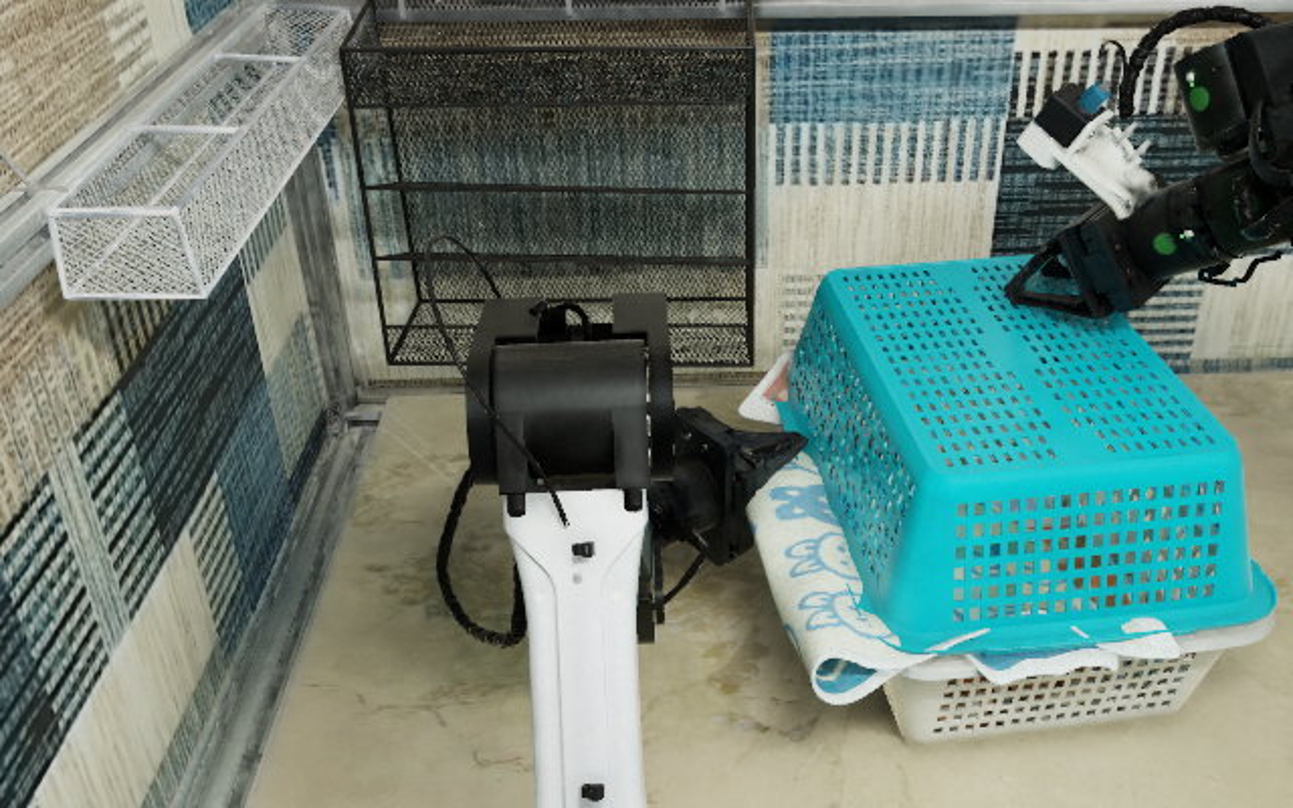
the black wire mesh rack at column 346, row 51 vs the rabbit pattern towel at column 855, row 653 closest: the rabbit pattern towel
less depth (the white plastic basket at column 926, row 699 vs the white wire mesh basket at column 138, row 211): the white wire mesh basket
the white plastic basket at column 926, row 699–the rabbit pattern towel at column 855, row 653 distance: 0.082 metres
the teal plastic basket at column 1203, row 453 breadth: 0.263 metres
